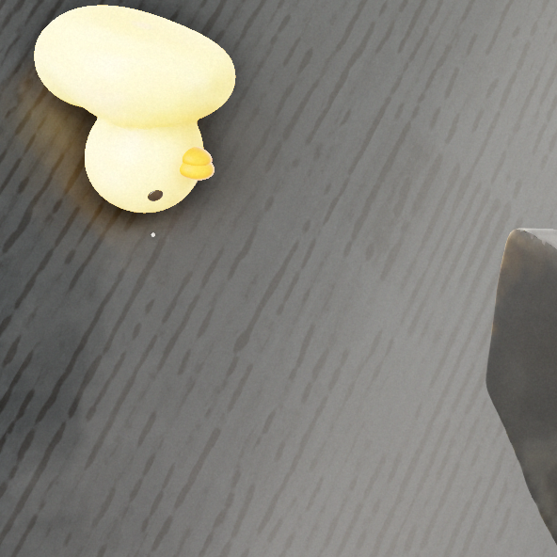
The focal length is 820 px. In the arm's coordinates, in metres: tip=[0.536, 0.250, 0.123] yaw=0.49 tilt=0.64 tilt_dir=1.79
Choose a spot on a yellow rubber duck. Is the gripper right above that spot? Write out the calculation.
Yellow rubber duck: at (166, 73)
Where the gripper would land: (67, 348)
Gap right in the picture ≈ 0.017 m
Gap up in the picture ≈ 0.057 m
Picture right, in the arm's axes = (cos(yaw), sin(yaw)) = (cos(0.49), sin(0.49)) = (0.882, 0.471)
Picture up, in the arm's axes = (-sin(yaw), cos(yaw)) = (-0.471, 0.882)
Move = gap right * picture right + gap up * picture up = 0.017 * (0.882, 0.471) + 0.057 * (-0.471, 0.882) = (-0.012, 0.058) m
New position = tip + move = (0.536, 0.250) + (-0.012, 0.058) = (0.524, 0.308) m
Distance to move = sqrt((-0.012)^2 + 0.058^2) = 0.059 m
Lined up (within 0.02 m)? 0.059 >= 0.02, so no
